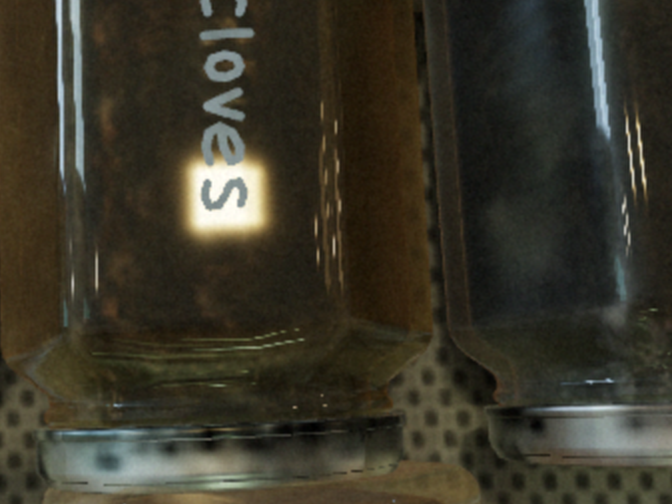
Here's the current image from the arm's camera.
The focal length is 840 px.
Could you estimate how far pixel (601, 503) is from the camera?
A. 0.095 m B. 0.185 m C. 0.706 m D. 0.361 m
B
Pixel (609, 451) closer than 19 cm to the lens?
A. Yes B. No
A
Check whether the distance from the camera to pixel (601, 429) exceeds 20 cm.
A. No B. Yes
A
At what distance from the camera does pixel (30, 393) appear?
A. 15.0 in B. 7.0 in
B
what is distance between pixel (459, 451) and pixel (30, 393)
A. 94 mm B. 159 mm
A
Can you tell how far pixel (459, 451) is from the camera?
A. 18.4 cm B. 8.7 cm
A
